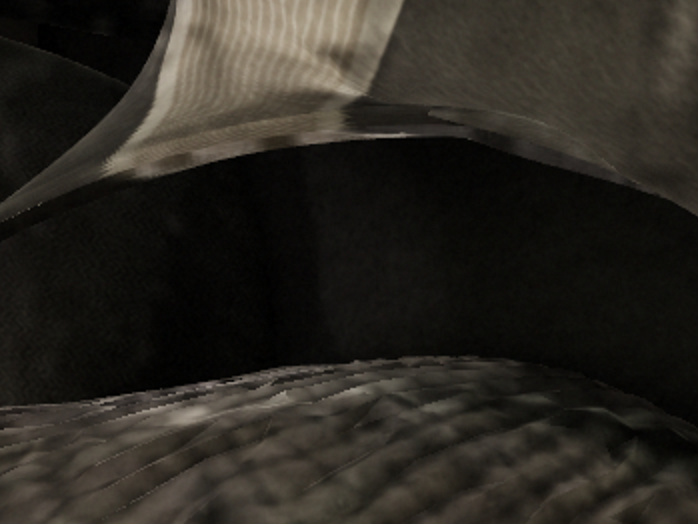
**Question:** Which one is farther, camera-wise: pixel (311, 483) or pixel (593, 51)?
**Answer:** Pixel (311, 483)

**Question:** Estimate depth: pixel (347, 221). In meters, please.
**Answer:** Roughly 0.372 meters

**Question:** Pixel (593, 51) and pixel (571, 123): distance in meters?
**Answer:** Roughly 0.013 meters

